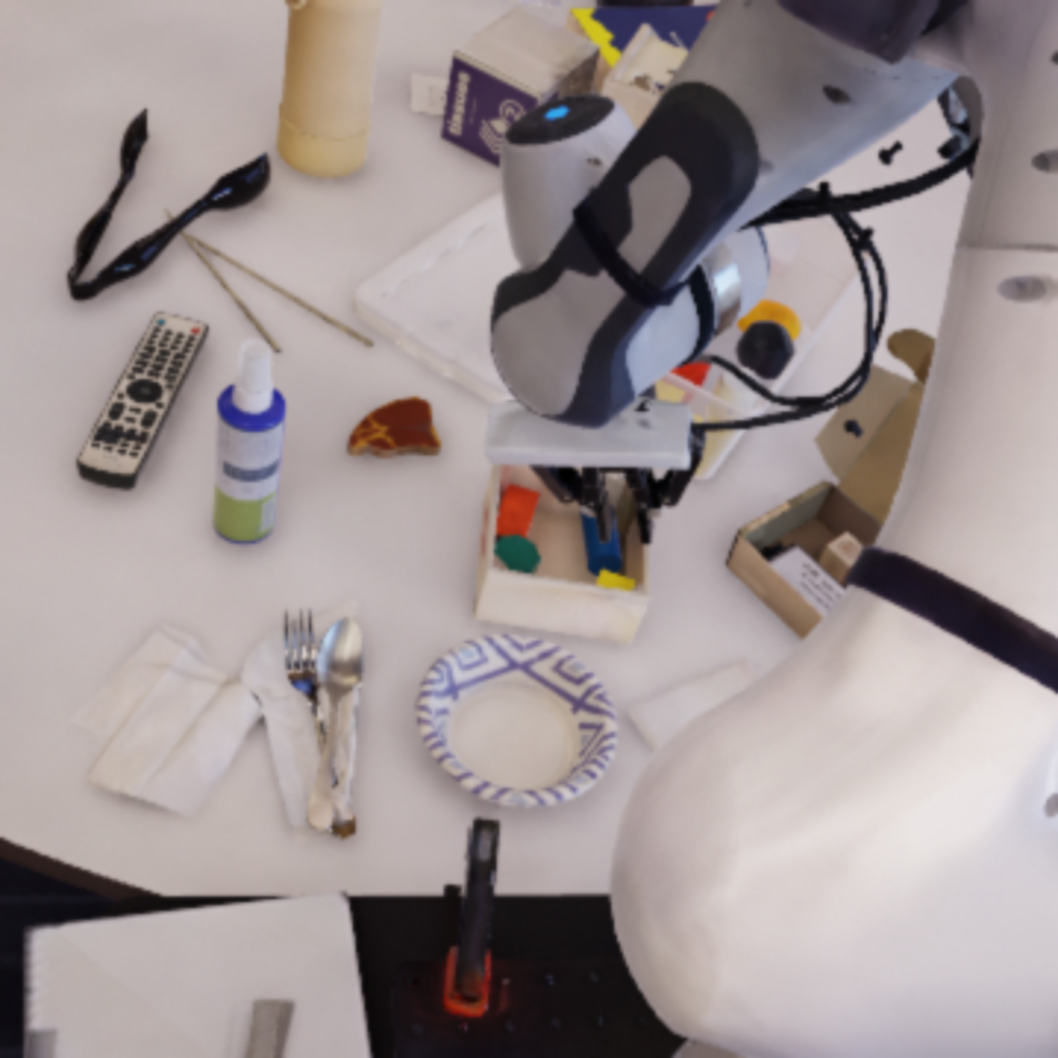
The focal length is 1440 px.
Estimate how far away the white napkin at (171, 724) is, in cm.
108.7
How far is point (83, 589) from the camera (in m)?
1.099
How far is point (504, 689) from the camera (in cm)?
111.7
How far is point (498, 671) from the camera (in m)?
1.113
